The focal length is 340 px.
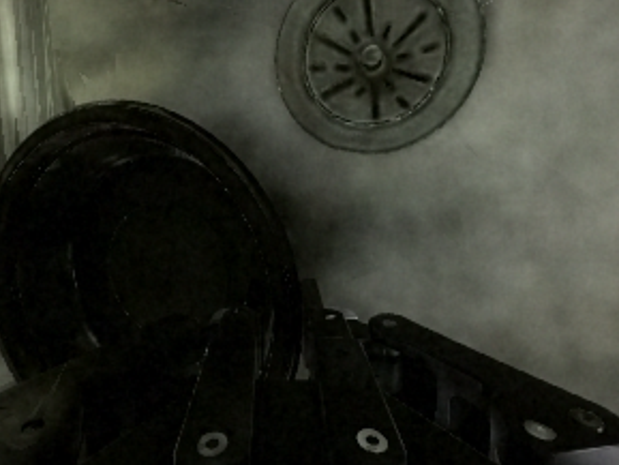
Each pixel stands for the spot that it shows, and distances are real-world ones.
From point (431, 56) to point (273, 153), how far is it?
0.11m

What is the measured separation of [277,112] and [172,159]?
72 mm

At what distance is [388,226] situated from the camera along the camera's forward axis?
20.8cm

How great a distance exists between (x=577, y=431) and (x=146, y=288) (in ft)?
0.65

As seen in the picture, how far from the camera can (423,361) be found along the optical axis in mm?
99

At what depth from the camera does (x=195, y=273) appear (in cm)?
19.3

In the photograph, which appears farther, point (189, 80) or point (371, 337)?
point (189, 80)

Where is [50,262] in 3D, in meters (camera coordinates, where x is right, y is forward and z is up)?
(-0.162, 0.198, -0.017)

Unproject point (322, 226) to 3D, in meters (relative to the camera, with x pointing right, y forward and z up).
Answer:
(0.005, 0.216, 0.006)

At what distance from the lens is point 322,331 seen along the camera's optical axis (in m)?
0.10

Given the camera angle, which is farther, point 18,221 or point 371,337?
point 18,221

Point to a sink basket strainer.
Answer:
[399,31]

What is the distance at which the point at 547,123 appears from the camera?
7.21 inches

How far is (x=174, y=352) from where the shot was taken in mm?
101

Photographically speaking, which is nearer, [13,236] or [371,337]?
[371,337]

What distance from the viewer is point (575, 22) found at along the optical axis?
0.17m

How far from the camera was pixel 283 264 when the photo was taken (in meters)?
0.14

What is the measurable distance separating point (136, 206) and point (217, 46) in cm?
11.4
